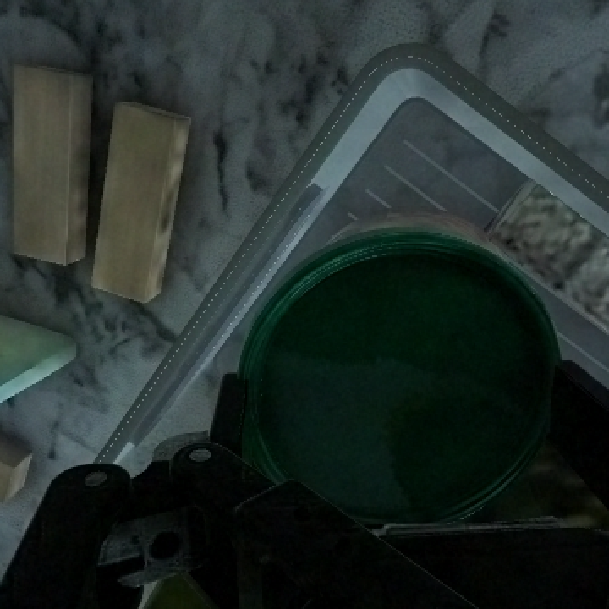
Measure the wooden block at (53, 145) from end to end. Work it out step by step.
Physical size: about 7.5 cm
Opposite edges: (53, 67), (53, 262)
Size in pixels = 262 - 67 = 195 px
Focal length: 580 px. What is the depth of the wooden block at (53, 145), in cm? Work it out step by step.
Depth = focal length * physical size / size in pixels = 580 * 7.5 / 195 = 22.3 cm
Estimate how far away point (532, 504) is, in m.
0.162
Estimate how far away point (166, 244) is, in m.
0.242
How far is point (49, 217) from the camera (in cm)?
23.5
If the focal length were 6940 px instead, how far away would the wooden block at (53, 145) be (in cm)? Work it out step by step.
Depth = focal length * physical size / size in pixels = 6940 * 7.5 / 195 = 266.9 cm
